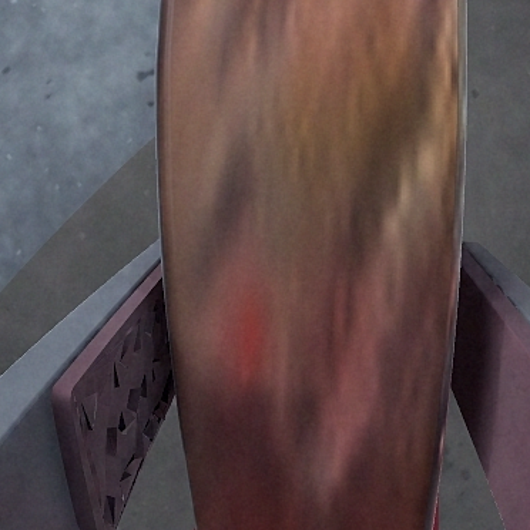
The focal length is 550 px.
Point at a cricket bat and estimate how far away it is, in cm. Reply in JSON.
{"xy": [294, 10], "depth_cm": 5.7}
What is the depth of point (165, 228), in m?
0.062
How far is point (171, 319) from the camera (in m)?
0.063
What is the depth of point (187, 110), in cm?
6.0
